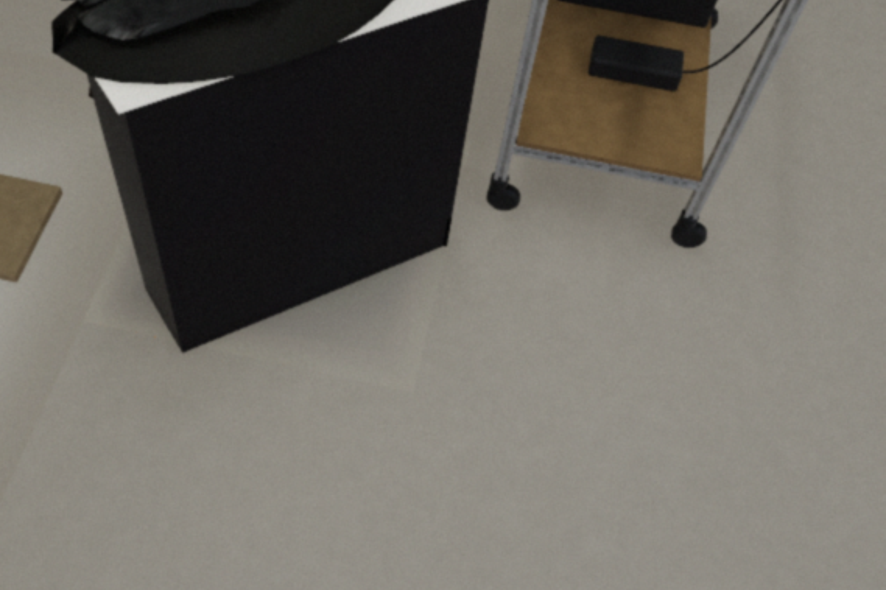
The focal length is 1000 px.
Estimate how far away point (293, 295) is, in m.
1.487
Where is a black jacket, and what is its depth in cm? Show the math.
Location: (285, 2)
Opposite edges: (65, 8), (384, 8)
Size in the image = 384 - 65 = 319 px
True size ≈ 35.0 cm
Distance = focal length · true size / size in the image = 1000 · 35.0 / 319 = 109.7 cm
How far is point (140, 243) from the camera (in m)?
1.349
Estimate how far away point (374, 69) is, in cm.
118.1
